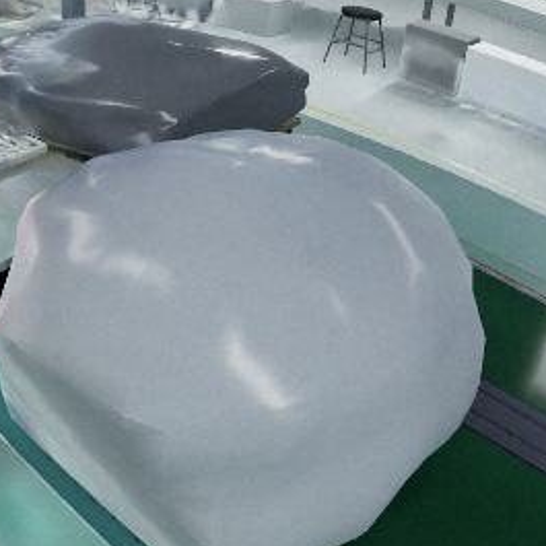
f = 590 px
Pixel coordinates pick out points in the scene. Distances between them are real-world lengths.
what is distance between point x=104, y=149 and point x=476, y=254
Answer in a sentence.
I get 566 mm.

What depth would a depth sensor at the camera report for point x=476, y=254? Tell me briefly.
871 mm, roughly.

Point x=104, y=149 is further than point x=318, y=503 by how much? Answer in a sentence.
It's 328 mm deeper.

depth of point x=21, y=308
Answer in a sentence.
It's about 444 mm away.

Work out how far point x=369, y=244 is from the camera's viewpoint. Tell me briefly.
Close to 476 mm.

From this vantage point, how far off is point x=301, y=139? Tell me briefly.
578 mm or so.

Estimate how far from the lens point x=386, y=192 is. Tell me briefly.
528 mm.

